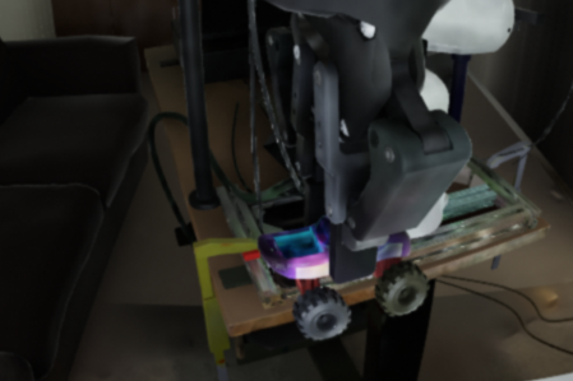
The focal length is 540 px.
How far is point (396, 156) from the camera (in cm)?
15.9
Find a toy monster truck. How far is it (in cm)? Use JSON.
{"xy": [299, 258], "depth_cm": 23.3}
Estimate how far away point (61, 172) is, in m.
1.621
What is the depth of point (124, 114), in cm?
202.0
